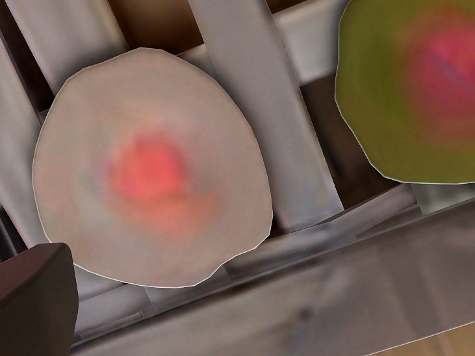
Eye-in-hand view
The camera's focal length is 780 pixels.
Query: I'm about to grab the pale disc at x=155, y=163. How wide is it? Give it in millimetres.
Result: 62 millimetres
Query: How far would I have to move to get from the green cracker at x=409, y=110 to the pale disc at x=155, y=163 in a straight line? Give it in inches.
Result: 2.6 inches
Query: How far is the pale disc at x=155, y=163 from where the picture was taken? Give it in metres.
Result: 0.206 metres
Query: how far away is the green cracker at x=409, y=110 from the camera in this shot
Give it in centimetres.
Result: 19.7 centimetres
